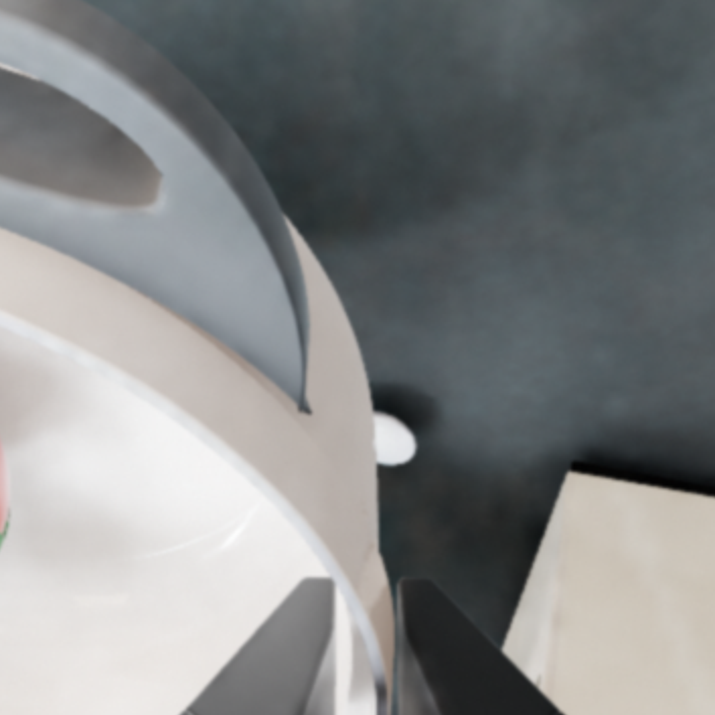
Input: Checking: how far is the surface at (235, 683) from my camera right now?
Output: 104 mm.
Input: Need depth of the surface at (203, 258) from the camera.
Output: 97 mm.
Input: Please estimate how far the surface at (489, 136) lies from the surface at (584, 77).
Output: 19 mm.
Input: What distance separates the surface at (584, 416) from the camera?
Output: 239 mm.
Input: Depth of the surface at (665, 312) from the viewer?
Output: 219 mm.
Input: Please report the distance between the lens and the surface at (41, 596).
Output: 191 mm.
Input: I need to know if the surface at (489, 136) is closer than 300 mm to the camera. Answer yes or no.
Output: Yes.
